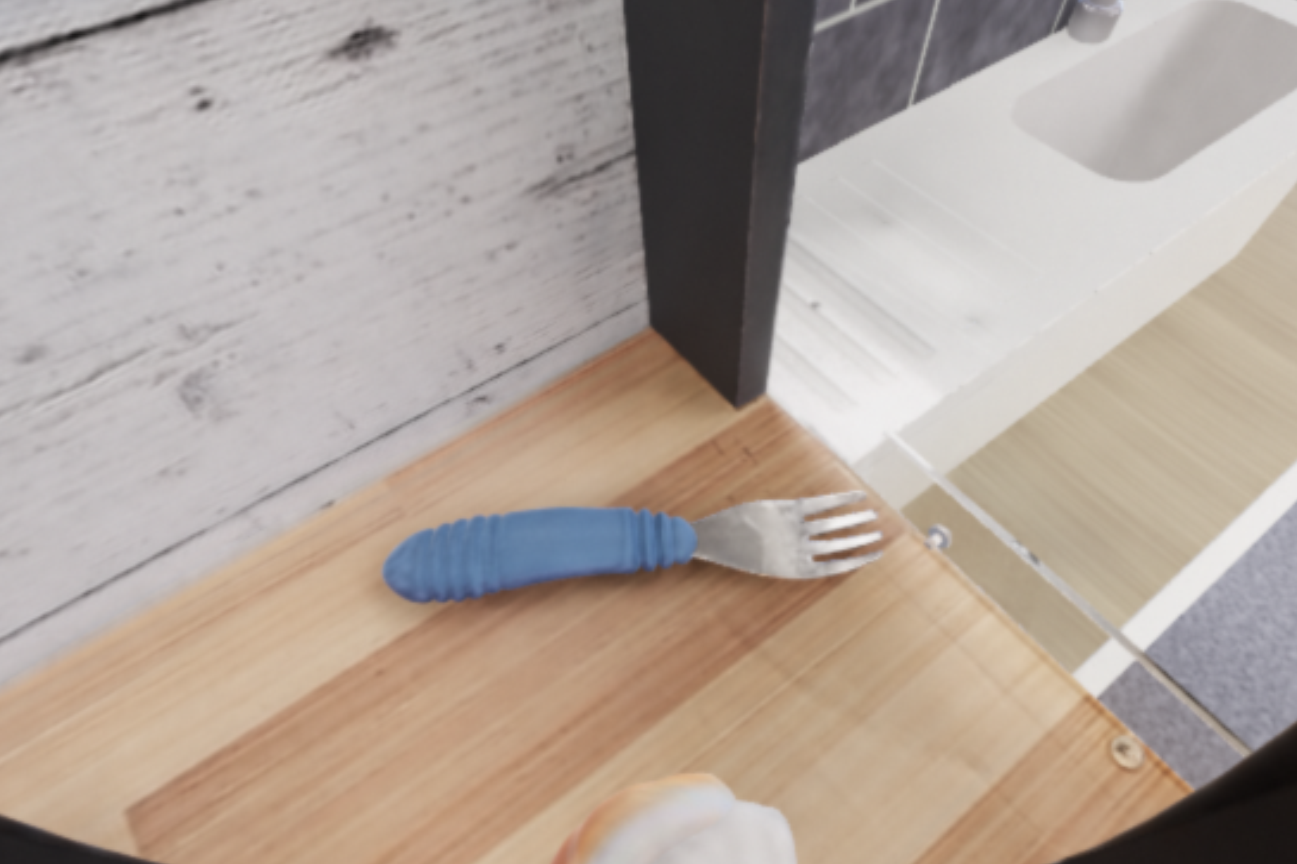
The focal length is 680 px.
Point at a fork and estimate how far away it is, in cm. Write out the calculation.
Position in the image: (617, 548)
Opposite edges: (383, 562), (834, 532)
Apparent size = sqrt((834 - 383)^2 + (562 - 532)^2) = 452 px
Physical size: about 12.2 cm
Depth = focal length * physical size / apparent size = 680 * 12.2 / 452 = 18.4 cm
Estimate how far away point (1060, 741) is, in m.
0.166
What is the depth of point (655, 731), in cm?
16.8
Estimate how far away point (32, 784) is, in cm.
16.2
